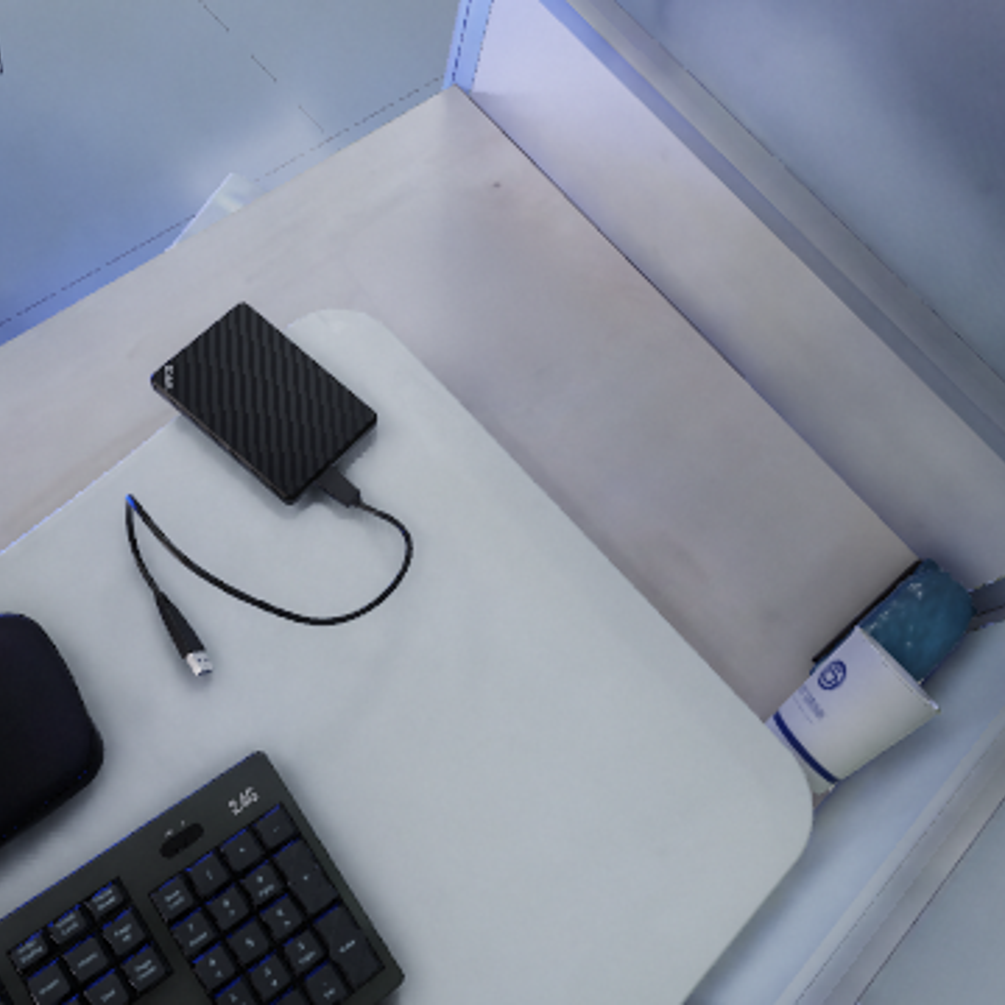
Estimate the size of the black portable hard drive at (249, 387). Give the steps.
Actual size ≈ 11.7 cm
Endpoints: (195, 340), (336, 463)
Apparent size = √((336 - 195)² + (463 - 340)²) = 187 px
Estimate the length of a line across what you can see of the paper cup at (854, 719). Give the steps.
Actual size ≈ 6.2 cm
Endpoints: (818, 667), (877, 753)
Apparent size = √((877 - 818)² + (753 - 667)²) = 104 px
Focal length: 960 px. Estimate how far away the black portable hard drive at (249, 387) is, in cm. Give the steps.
Depth = focal length · actual size / apparent size = 960 · 11.7 / 187 = 60.1 cm
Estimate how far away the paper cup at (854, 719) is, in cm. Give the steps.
Depth = focal length · actual size / apparent size = 960 · 6.2 / 104 = 57.2 cm
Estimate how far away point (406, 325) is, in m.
0.713
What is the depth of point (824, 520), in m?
0.727
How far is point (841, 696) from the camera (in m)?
0.595
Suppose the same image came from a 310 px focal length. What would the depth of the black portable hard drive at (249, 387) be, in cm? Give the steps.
Depth = focal length · actual size / apparent size = 310 · 11.7 / 187 = 19.4 cm
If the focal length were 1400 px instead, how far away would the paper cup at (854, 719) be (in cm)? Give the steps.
Depth = focal length · actual size / apparent size = 1400 · 6.2 / 104 = 83.5 cm
